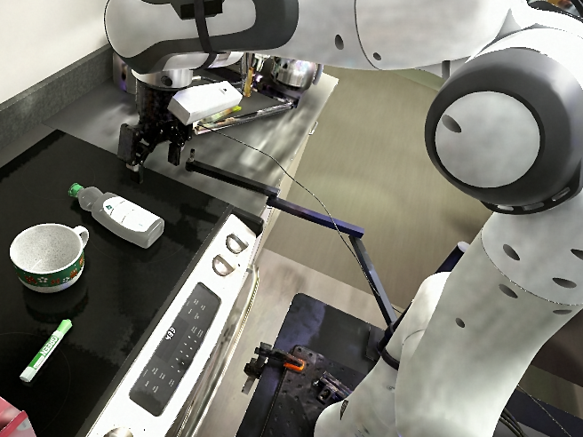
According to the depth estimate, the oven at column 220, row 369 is 97.5 centimetres from the camera.
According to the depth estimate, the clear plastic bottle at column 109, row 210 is 93.6 centimetres from the camera.
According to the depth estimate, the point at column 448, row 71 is 37.6 centimetres from the camera.
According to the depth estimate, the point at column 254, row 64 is 144.7 centimetres from the camera.
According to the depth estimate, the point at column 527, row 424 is 95.6 centimetres from the camera.
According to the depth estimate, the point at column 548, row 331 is 40.2 centimetres from the camera.
